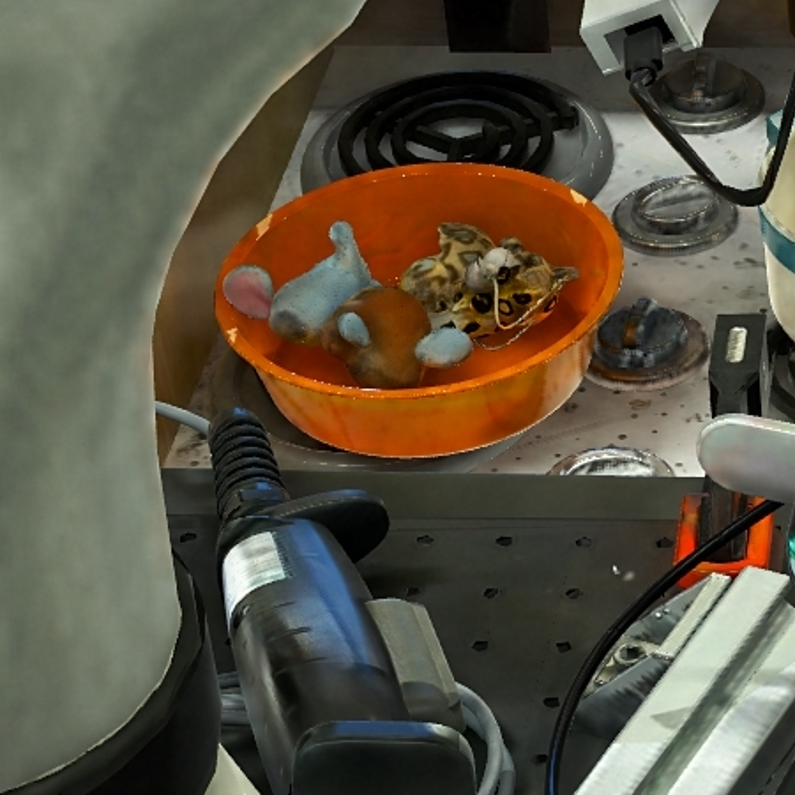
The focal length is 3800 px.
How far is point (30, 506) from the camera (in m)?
0.773
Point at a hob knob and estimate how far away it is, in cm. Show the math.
Pixel: (656, 200)
Endpoints: (632, 204), (720, 204)
Apparent span = 720 − 632 = 88 px
True span ≈ 3.7 cm
Distance from the camera = focal length × true span ÷ apparent span = 3800 × 3.7 ÷ 88 = 159.8 cm
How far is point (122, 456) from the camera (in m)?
0.793
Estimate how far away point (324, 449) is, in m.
1.475
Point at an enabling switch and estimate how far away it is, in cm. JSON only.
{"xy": [327, 688], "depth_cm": 102.9}
